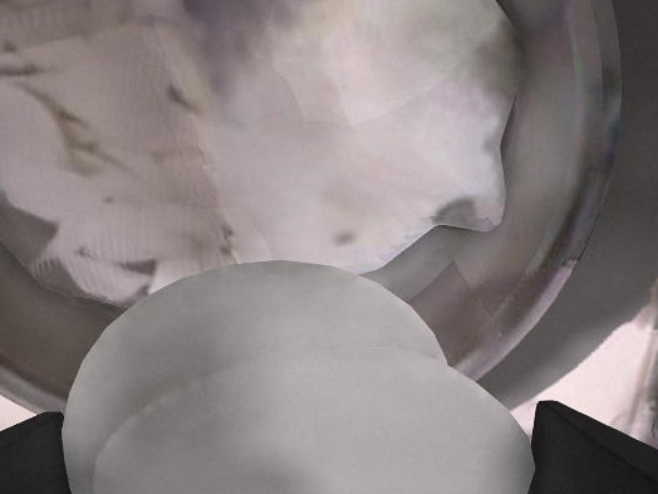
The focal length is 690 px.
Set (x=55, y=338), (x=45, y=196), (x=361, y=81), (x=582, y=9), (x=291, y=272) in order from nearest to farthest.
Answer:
(x=291, y=272) → (x=582, y=9) → (x=361, y=81) → (x=45, y=196) → (x=55, y=338)

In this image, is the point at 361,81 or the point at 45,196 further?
the point at 45,196

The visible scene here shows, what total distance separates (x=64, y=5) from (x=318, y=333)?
0.825ft

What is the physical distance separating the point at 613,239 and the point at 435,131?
13.3 cm

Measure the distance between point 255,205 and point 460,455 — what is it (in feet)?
0.802

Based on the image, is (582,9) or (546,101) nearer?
(582,9)

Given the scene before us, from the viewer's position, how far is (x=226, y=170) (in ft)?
1.062

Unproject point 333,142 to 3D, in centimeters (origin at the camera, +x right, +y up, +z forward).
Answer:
(0.2, 4.8, 31.8)

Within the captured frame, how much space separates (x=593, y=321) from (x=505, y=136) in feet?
0.446

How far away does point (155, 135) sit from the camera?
314mm

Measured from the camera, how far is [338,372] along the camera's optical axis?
0.313 feet

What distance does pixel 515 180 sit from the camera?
34.0 centimetres

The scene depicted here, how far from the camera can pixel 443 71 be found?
305mm

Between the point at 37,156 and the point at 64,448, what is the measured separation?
24.6 centimetres

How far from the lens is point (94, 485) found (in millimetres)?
103

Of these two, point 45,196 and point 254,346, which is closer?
point 254,346

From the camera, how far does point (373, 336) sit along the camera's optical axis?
0.093 metres

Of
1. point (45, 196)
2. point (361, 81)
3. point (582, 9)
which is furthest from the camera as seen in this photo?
point (45, 196)

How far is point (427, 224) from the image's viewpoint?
13.86 inches

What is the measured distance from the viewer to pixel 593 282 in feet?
1.287

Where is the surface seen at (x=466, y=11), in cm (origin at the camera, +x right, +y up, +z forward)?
(5.9, 10.1, 29.6)

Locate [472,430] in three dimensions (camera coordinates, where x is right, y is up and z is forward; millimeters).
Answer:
(21, -27, 100)
